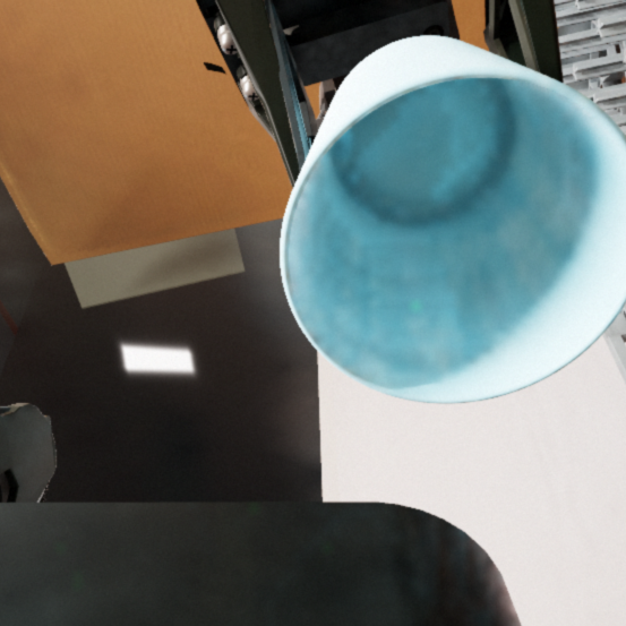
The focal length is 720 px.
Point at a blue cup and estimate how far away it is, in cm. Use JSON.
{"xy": [436, 186], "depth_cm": 22.7}
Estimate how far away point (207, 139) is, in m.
0.98
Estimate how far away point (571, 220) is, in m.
0.18
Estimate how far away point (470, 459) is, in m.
0.69
